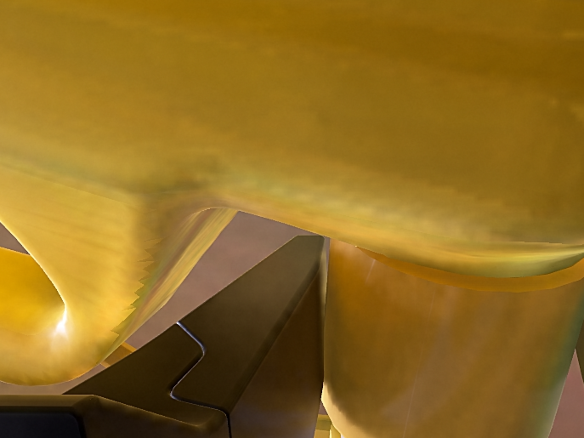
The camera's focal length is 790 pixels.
Please tell me the depth of the surface at 90,123 as seen from the camera. Round it. 7 cm.
Check whether the surface at 346,328 lies at a greater depth than the surface at 172,413. True or false? True.
So is the surface at 112,142 further from the camera than 3 cm, would you say? True or false? True.
